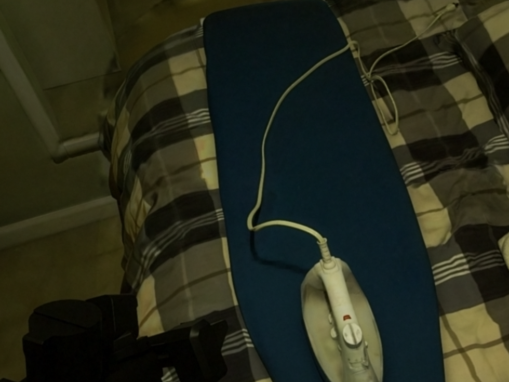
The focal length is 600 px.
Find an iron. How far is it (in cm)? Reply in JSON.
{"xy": [348, 342], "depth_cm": 83.5}
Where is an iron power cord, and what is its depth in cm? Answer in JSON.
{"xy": [325, 255], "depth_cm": 89.7}
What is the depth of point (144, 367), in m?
0.592
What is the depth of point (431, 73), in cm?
142.2
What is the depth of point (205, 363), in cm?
57.5
